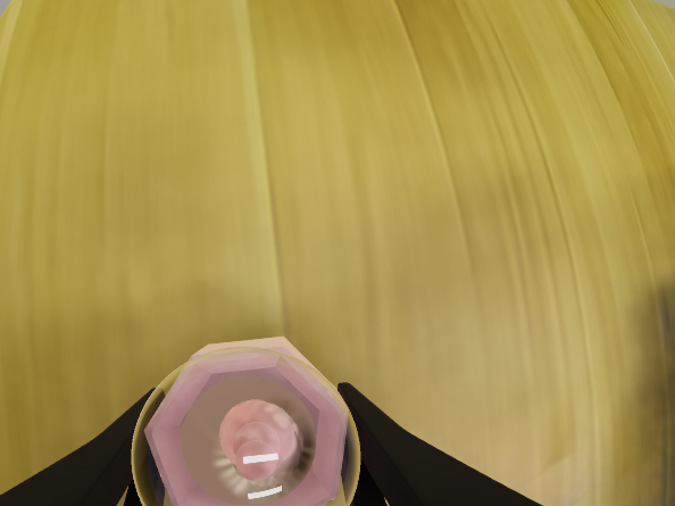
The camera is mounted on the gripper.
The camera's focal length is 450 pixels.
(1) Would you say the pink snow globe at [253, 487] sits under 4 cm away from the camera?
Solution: Nope
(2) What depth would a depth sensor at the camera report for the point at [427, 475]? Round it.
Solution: Approximately 7 cm
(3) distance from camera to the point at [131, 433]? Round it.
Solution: Approximately 8 cm
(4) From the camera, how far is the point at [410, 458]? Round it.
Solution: Approximately 7 cm
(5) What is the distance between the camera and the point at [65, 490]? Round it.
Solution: Approximately 5 cm
